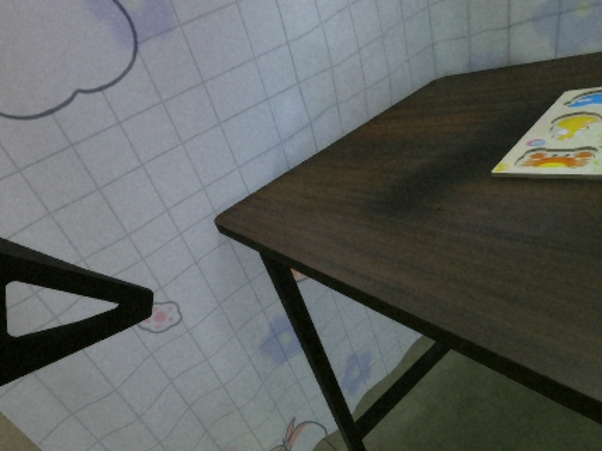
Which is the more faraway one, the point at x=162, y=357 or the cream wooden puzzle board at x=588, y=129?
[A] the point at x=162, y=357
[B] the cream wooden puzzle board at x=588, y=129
A
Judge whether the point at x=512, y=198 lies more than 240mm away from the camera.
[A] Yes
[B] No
A
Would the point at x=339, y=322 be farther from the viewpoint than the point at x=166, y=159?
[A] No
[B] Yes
B
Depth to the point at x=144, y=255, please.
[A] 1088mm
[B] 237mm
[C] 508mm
C
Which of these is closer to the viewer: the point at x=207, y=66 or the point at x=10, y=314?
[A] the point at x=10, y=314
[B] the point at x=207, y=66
A
